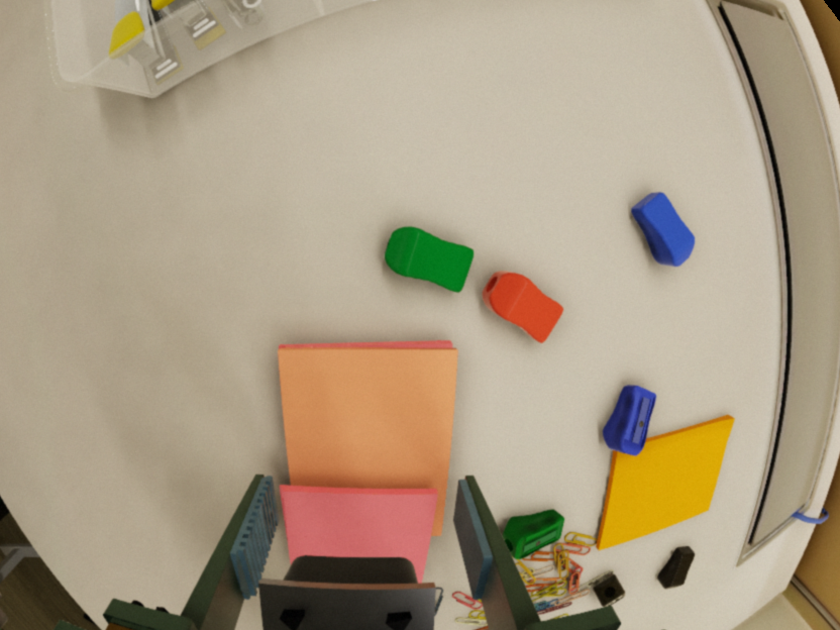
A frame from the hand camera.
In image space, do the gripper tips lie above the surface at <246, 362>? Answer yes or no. No
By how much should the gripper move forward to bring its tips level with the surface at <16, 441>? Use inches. Around 1.5 inches
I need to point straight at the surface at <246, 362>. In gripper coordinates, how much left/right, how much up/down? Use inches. Left 2.2 inches and up 1.9 inches
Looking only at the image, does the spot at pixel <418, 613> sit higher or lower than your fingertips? Lower
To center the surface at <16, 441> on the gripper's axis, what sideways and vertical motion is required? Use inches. Left 9.9 inches and down 0.5 inches
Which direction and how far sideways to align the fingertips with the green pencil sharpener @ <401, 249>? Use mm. Right 14 millimetres
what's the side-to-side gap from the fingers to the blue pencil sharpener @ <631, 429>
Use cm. Right 13.5 centimetres
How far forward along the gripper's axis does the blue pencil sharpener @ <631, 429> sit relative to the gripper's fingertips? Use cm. Around 2.0 centimetres
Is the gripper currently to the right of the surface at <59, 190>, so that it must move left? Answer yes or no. Yes
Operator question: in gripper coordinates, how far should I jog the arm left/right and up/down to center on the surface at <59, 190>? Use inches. Left 6.5 inches and up 5.7 inches
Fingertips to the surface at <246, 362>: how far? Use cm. Around 8.2 centimetres
